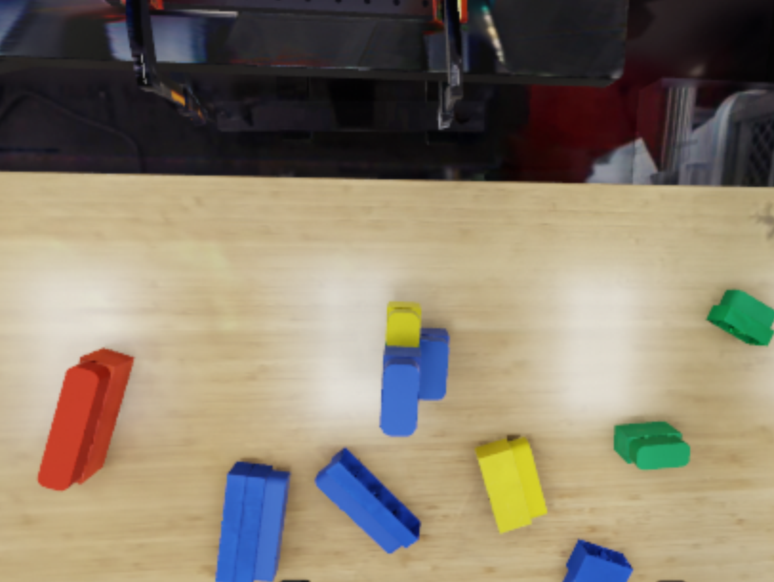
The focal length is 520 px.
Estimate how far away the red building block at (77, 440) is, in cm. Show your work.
Real size ~ 13.5 cm
Edge pixels: (63, 490), (104, 349)
Size in the image = sqrt((104 - 63)**2 + (490 - 349)**2) = 147 px
Depth = focal length * real size / size in the image = 520 * 13.5 / 147 = 47.8 cm
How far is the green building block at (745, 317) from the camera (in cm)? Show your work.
Real size ~ 6.5 cm
Edge pixels: (720, 303), (773, 334)
Size in the image = sqrt((773 - 720)**2 + (334 - 303)**2) = 61 px
Depth = focal length * real size / size in the image = 520 * 6.5 / 61 = 55.4 cm
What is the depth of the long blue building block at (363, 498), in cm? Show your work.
Real size ~ 13.0 cm
Edge pixels: (329, 463), (410, 545)
Size in the image = sqrt((410 - 329)**2 + (545 - 463)**2) = 115 px
Depth = focal length * real size / size in the image = 520 * 13.0 / 115 = 58.8 cm
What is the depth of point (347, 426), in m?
0.57
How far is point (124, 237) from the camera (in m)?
0.50
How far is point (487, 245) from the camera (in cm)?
54.7
